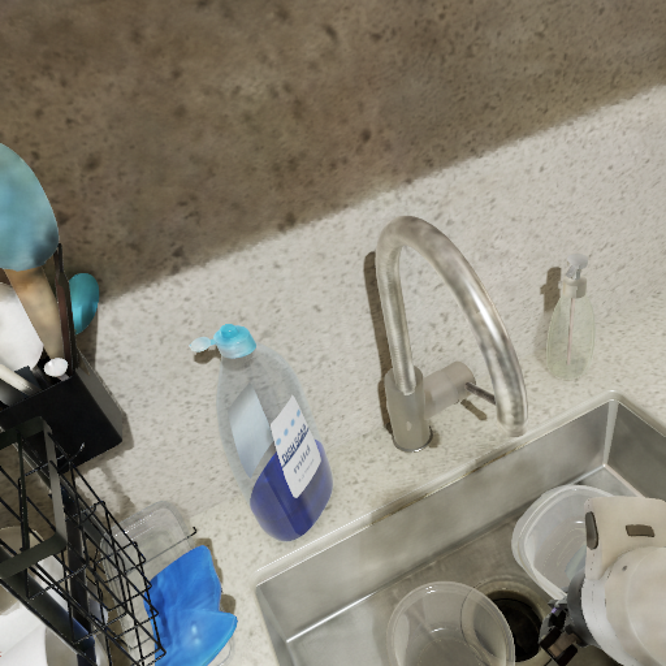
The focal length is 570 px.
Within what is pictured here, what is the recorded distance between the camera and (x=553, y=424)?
28.83 inches

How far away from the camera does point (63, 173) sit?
454 mm

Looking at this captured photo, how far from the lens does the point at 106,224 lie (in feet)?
1.602

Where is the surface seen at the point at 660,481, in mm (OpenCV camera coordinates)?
(425, 193, 735)

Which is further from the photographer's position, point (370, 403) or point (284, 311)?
point (370, 403)

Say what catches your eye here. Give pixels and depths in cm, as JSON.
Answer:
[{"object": "faucet", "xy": [498, 370], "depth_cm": 41.6}, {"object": "dish soap bottle", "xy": [289, 475], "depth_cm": 60.0}, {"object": "dark utensil", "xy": [61, 311], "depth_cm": 42.0}]

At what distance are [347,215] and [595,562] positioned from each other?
1.262 ft

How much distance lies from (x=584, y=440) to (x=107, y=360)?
2.035 feet

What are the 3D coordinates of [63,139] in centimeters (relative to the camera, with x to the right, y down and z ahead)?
(-21.1, -15.1, 44.2)

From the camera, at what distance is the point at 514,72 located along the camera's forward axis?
1.884ft

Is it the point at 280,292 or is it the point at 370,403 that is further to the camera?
the point at 370,403

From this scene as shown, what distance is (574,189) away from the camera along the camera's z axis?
0.692m

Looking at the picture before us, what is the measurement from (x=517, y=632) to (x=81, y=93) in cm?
75.7

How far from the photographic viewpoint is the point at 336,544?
2.197 feet

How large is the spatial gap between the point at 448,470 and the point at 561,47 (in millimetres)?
486

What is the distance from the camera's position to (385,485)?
2.285ft

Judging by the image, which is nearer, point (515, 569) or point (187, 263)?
point (187, 263)

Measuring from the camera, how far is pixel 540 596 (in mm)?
712
